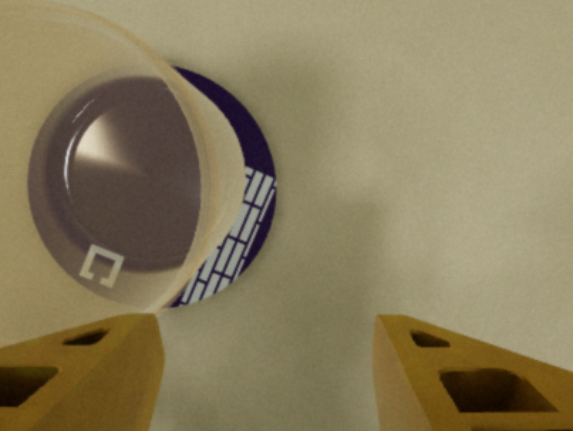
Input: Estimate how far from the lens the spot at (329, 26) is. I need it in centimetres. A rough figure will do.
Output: 22cm.
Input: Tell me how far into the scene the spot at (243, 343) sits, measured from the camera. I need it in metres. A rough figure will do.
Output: 0.24m.
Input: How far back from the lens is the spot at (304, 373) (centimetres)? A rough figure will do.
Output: 24cm.
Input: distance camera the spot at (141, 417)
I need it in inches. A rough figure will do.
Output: 3in.
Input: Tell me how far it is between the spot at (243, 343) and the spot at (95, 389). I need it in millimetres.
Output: 178mm.
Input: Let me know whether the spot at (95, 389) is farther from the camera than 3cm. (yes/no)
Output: Yes.
